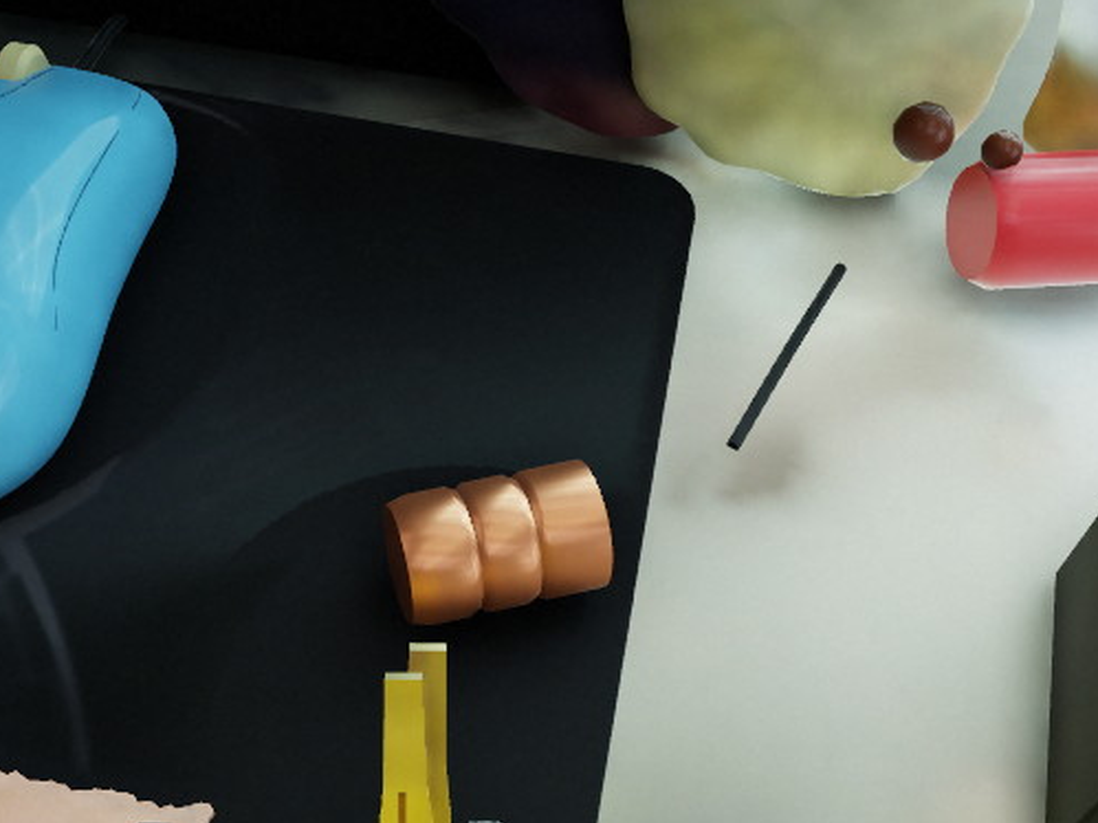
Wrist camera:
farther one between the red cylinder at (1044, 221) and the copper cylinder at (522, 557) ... the red cylinder
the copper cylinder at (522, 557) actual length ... 0.037 m
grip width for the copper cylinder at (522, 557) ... 0.022 m
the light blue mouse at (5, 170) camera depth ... 0.253 m
